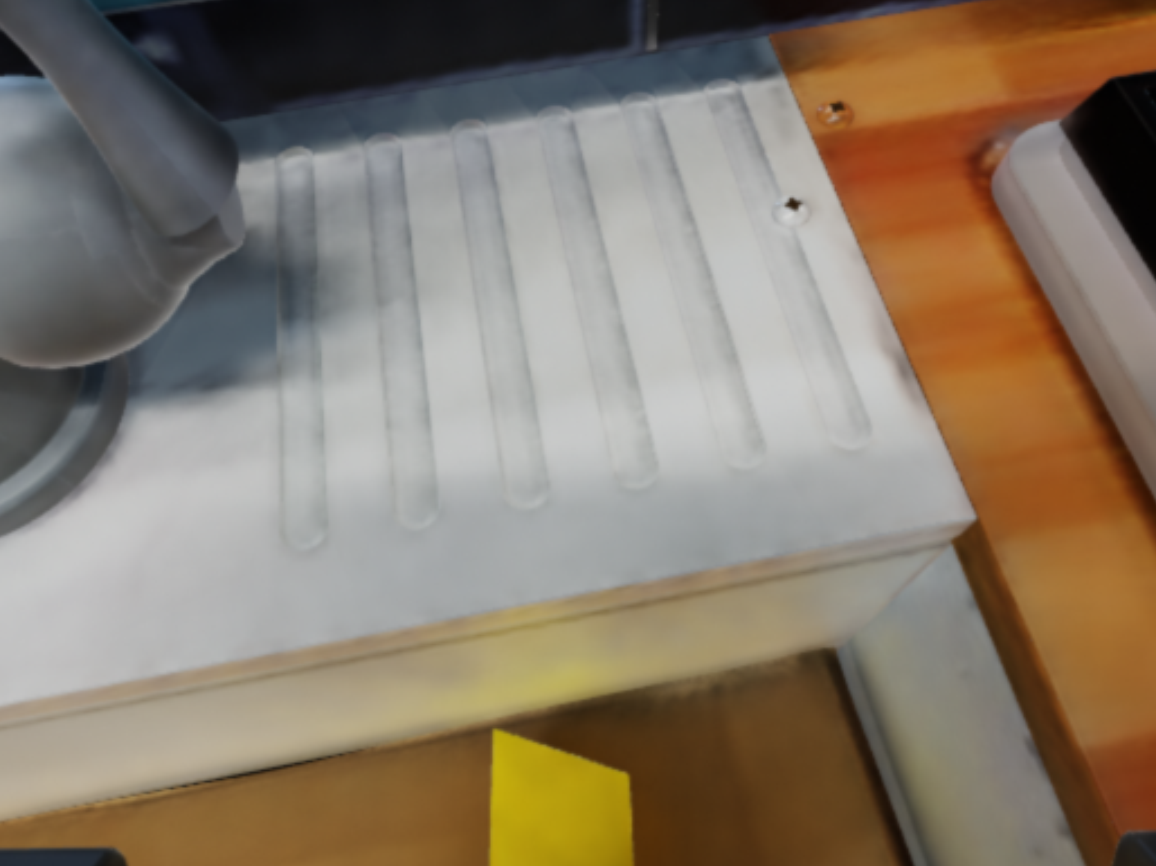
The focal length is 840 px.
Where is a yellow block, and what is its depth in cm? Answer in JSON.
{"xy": [561, 804], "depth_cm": 16.3}
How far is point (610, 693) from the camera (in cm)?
21.1
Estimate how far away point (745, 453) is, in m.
0.14
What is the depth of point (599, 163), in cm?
17.2
